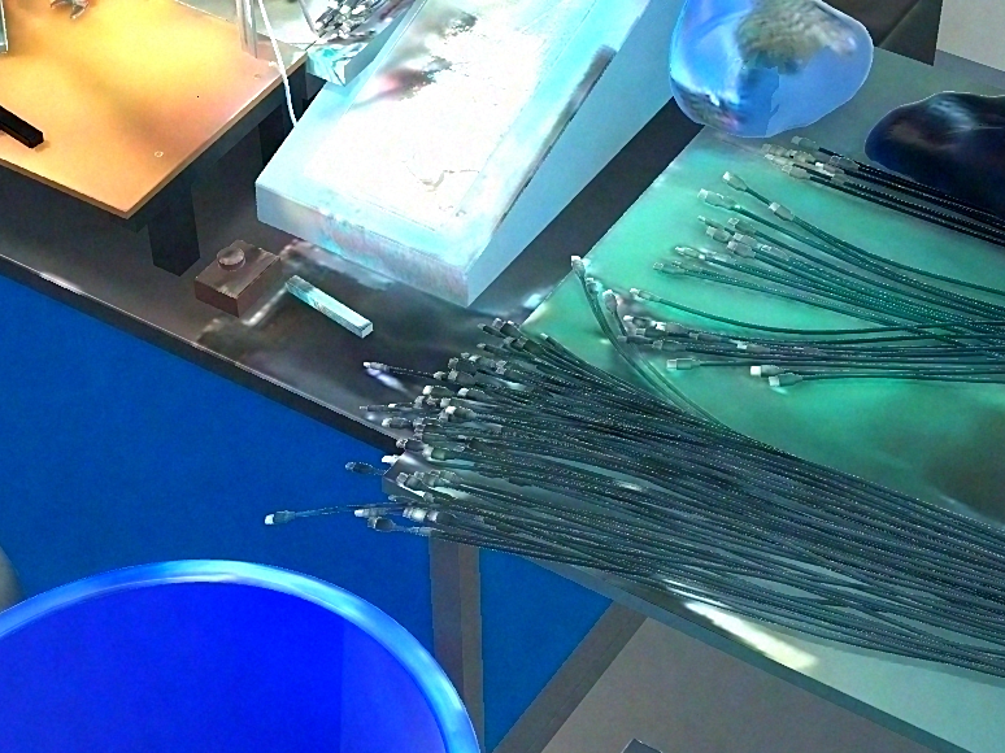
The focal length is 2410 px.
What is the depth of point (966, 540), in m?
1.792
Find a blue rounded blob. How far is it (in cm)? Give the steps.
Location: (736, 83)
Edge pixels: (668, 68), (869, 68)
Span in pixels = 869 - 668 = 201 px
Real span ~ 18.0 cm
Depth = focal length * real span / span in pixels = 2410 * 18.0 / 201 = 215.8 cm
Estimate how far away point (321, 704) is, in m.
2.174
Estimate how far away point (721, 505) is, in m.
1.854
